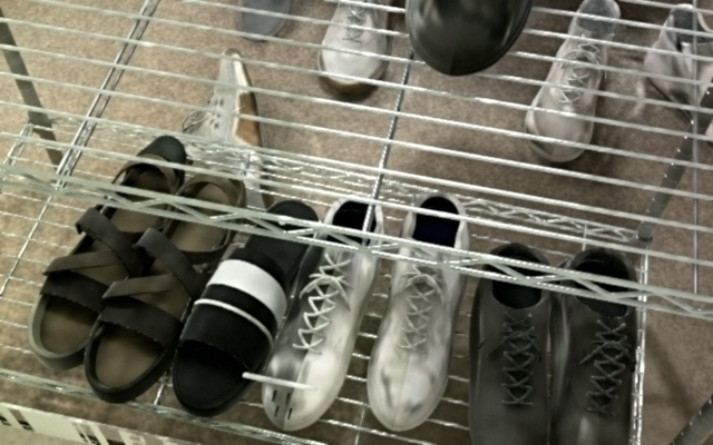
(1) Which is closest to the camera between the light grey shoe at pixel (407, 364) and point (146, 134)?
Solution: the light grey shoe at pixel (407, 364)
(2) For my depth test, please say which of the wire rack at pixel (636, 246) and point (673, 23) is the farther object.
Solution: point (673, 23)
(3) Find which of point (2, 364) and point (230, 268) lies farther from the camera.
Solution: point (2, 364)
(4) Which of point (685, 276) and point (583, 314) is the camera farther from?
Solution: point (685, 276)
(5) What distance is point (40, 68) from the camera at?
Solution: 1.53 meters
(6) Please give distance of the wire rack at pixel (636, 246) from the light grey shoe at pixel (407, 364).
Solution: 0.40 meters
(7) How far off is point (583, 314) from point (146, 134)?
Solution: 0.66 meters
(8) distance from point (230, 268) to point (685, 276)?
Solution: 0.70 meters
